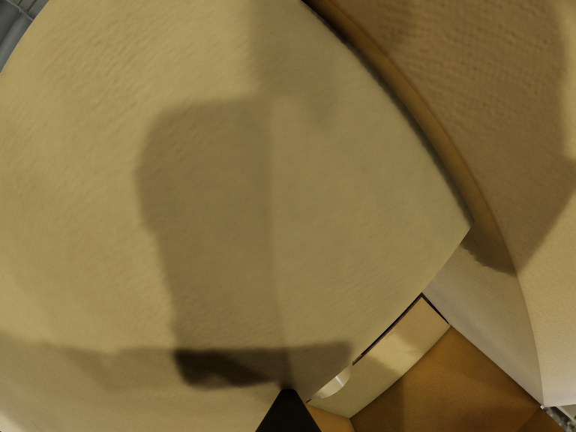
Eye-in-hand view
Query: How far is the spot at 304,403 displaced sideways from the gripper fingers?
Result: right 30 millimetres
Query: Give the up/down error between the gripper's forward axis and the spot at 304,403, measured in the wrist camera view.
Result: down 294 millimetres
Query: lateral delta fingertips to the spot at 527,364
Result: right 195 millimetres
Query: To get the tool pointing straight at the spot at 453,396, which way do I go and by how much?
Result: right 276 millimetres, down 254 millimetres
Query: From where this photo was taken, how far away is the spot at 527,364?
Result: 128 millimetres
